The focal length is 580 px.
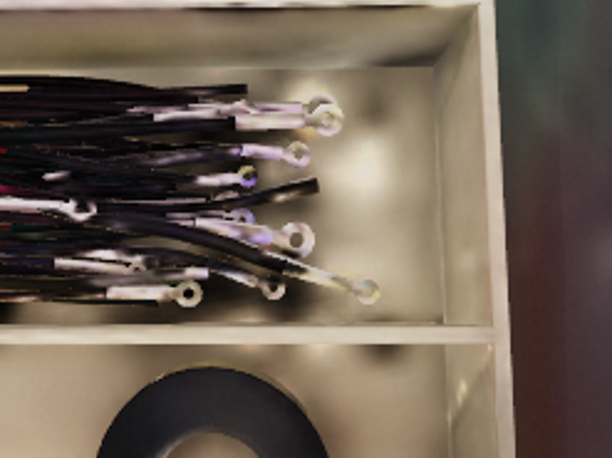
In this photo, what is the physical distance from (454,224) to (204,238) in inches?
3.30

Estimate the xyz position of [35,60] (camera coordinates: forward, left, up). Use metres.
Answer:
(0.201, 0.096, 0.059)

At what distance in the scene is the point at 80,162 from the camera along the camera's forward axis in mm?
184

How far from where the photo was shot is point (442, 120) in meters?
0.213

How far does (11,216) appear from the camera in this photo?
178 mm

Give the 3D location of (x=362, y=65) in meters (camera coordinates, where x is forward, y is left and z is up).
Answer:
(0.219, -0.020, 0.059)

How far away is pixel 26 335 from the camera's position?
6.13 inches

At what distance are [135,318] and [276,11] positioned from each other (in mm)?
112

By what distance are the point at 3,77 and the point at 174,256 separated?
83 mm

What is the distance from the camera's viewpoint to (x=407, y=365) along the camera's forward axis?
208mm

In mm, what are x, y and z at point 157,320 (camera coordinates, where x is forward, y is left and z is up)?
(201, 54, -34)

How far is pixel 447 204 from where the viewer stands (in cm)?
20.8

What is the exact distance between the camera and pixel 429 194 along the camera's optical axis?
21.7cm

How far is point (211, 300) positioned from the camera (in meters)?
0.204

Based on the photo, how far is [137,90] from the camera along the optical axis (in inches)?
7.67
